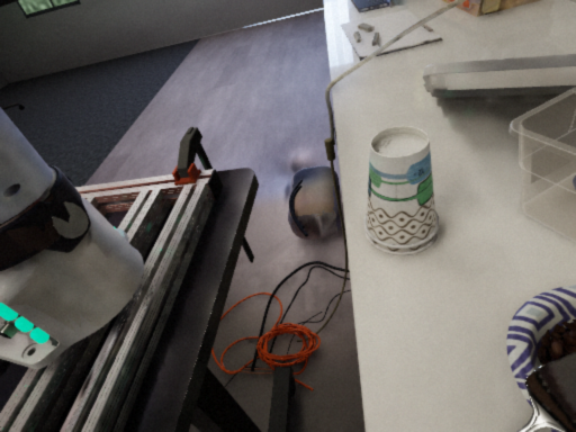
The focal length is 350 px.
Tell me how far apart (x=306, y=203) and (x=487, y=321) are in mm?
1232

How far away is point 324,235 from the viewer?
1586mm

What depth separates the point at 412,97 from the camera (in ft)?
2.25

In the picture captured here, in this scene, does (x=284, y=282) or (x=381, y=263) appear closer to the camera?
(x=381, y=263)

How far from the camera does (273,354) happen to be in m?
1.25

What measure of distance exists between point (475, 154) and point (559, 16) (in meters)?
0.59

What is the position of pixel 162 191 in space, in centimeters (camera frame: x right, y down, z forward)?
(-20.5, -4.0, 57.8)

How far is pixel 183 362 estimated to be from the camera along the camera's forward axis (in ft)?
1.25

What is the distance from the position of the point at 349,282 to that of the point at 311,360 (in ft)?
1.16

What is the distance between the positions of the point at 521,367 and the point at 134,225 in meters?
0.48

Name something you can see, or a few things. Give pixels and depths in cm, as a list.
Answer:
- white plastic lid [518,80]: 53.4 cm
- patterned paper bowl [522,327]: 28.6 cm

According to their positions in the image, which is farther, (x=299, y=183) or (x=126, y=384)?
(x=299, y=183)

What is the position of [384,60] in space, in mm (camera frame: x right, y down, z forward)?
(231, -375, 850)

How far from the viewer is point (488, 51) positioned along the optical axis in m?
0.76

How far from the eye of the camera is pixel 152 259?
1.496ft

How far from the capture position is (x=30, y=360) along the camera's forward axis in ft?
1.14

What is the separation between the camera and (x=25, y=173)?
0.985ft

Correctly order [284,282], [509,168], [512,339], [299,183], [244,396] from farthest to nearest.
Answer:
[299,183]
[284,282]
[244,396]
[509,168]
[512,339]
